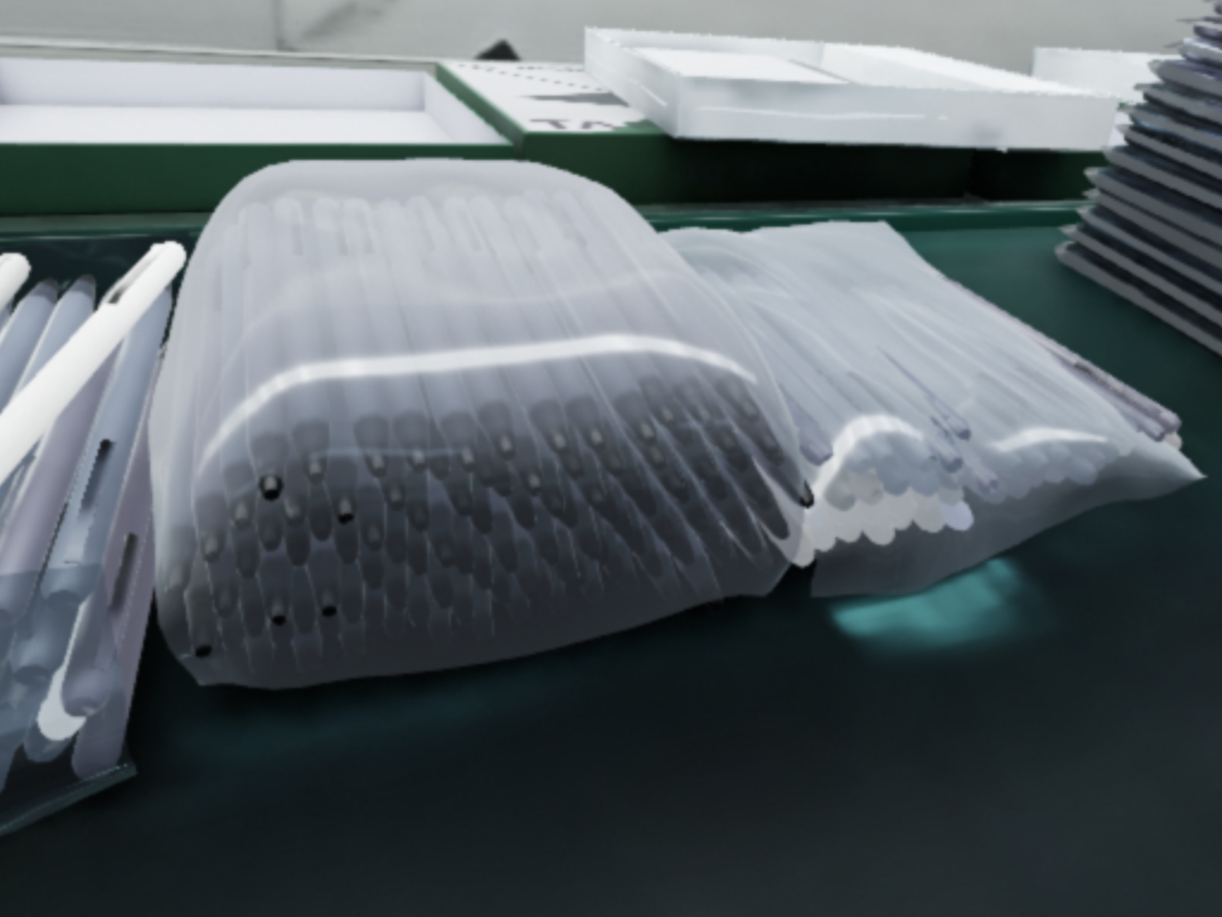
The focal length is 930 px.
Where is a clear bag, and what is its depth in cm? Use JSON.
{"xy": [352, 373], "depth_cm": 17.2}
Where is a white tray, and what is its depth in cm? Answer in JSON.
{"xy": [1001, 96], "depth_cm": 49.6}
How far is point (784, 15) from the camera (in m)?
0.863
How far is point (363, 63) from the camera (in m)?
0.741
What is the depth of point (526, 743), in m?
0.182
